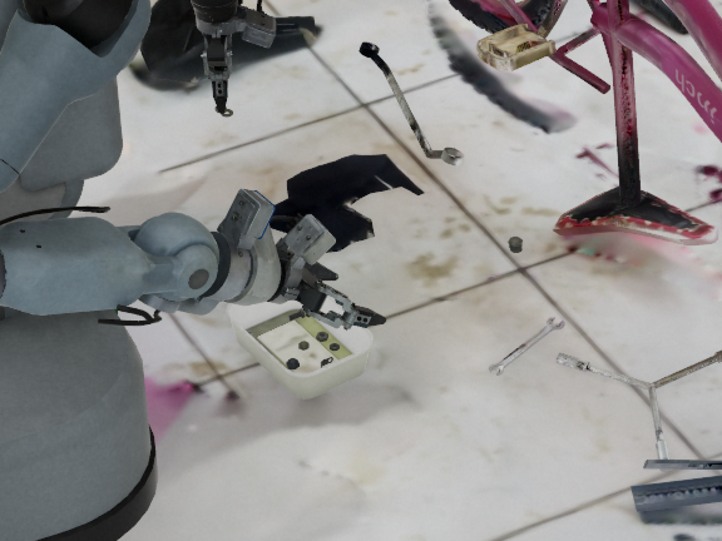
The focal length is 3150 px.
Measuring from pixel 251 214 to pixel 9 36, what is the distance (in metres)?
0.38

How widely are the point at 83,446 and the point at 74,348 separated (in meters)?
0.12

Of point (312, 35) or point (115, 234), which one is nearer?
point (115, 234)

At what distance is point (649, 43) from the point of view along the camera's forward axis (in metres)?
3.88

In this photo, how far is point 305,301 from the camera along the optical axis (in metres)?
3.59

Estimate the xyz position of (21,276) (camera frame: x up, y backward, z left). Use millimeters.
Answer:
(-6, -3310, 356)

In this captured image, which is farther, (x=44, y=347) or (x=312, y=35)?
(x=312, y=35)

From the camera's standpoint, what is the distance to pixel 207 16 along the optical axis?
4.17 metres

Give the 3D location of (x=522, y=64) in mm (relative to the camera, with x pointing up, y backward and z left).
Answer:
(254, -3876, -198)

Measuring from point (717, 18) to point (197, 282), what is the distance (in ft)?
2.44

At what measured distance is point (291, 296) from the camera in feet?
11.72

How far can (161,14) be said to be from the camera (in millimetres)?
4460

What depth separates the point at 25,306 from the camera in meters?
3.33

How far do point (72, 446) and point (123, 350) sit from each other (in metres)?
0.14

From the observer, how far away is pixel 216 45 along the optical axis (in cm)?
418.8

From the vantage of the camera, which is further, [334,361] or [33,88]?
[334,361]

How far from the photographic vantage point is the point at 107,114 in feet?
11.55
